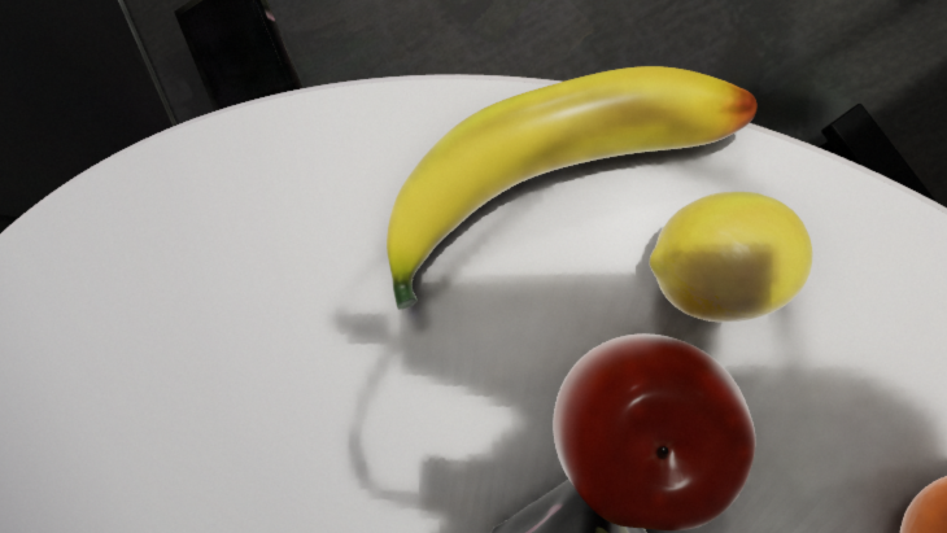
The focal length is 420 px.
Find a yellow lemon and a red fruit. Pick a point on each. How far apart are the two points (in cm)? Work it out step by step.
Yellow lemon: at (754, 237), depth ~ 14.7 cm
Red fruit: at (677, 455), depth ~ 14.2 cm
Offset in the image plane ~ 8.0 cm
Depth offset = 14.7 - 14.2 = 0.5 cm
Straight-line distance = sqrt(offset in the image plane**2 + depth offset**2) = sqrt(8.0**2 + 0.5**2) = 8.0 cm
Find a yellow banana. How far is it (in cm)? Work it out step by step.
Position in the image: (616, 104)
Edge pixels: (386, 239), (698, 72)
Apparent span = sqrt((698 - 386)**2 + (239 - 72)**2) = 354 px
True span ~ 15.0 cm
Distance from the camera = focal length * true span / apparent span = 420 * 15.0 / 354 = 17.8 cm
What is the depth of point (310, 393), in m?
0.240
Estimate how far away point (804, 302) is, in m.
0.195
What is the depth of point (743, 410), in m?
0.144
